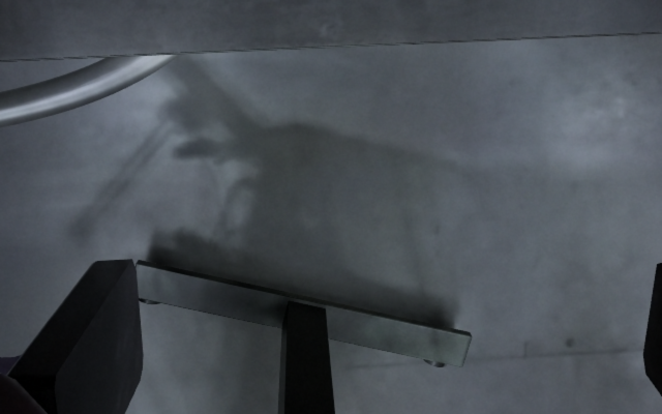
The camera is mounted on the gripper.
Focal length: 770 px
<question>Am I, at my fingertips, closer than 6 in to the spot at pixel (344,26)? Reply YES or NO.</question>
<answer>NO.</answer>
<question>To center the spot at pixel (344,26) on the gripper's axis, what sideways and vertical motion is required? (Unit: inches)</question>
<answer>0.1 in left, 0.6 in up.</answer>
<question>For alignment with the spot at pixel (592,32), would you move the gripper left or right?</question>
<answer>Right.</answer>
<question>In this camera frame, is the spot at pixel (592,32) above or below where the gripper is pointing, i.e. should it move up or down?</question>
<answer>Up.</answer>
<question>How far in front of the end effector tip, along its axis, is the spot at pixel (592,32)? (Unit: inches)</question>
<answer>11.6 in.</answer>
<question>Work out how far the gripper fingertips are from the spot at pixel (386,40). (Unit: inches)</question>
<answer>11.4 in.</answer>
